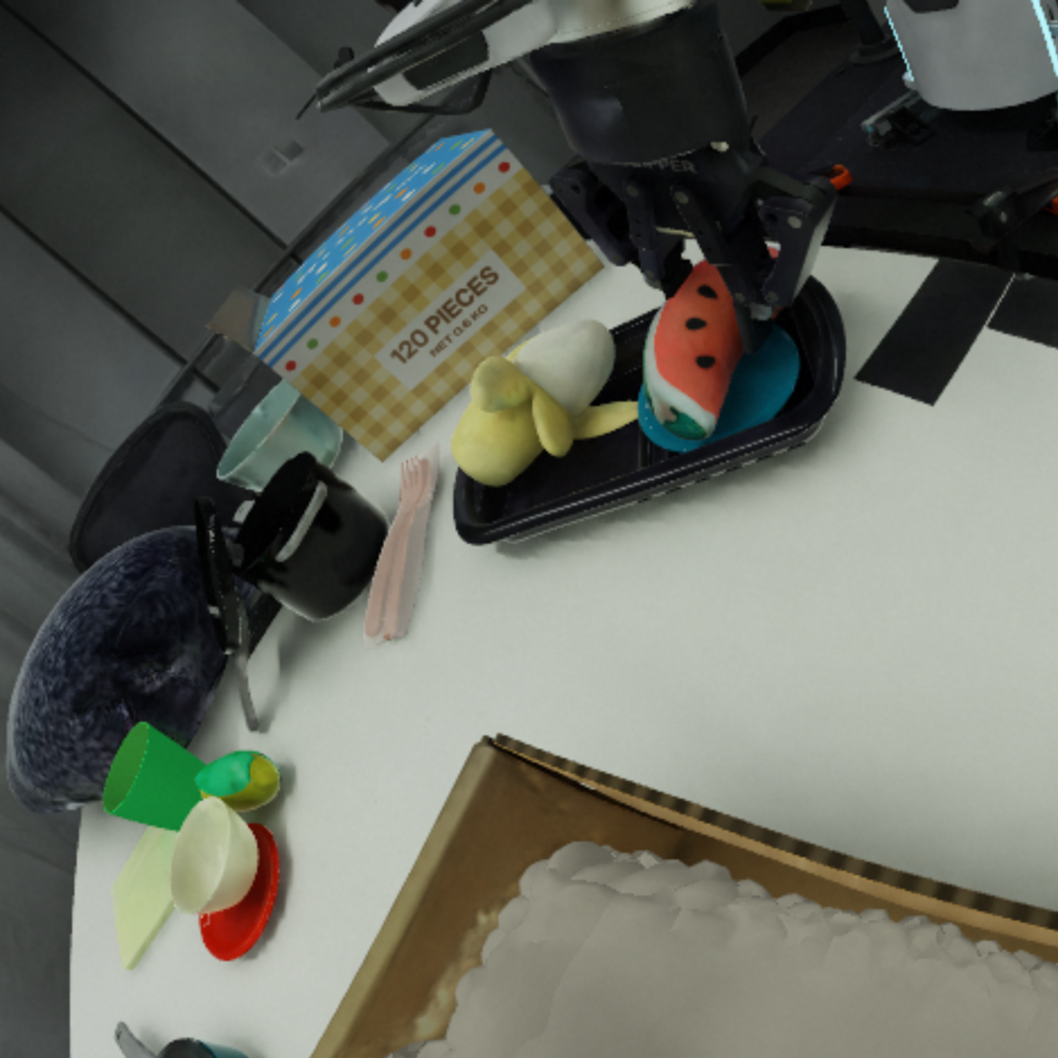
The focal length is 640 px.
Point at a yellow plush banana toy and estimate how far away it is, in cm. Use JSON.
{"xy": [560, 395], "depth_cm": 37.5}
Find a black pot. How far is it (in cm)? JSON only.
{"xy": [305, 551], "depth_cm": 43.9}
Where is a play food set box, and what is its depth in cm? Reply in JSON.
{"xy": [497, 247], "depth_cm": 50.5}
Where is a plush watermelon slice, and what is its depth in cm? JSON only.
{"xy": [702, 350], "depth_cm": 27.9}
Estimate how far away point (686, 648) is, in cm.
26.2
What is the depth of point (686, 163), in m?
0.210
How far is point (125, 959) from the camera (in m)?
0.394
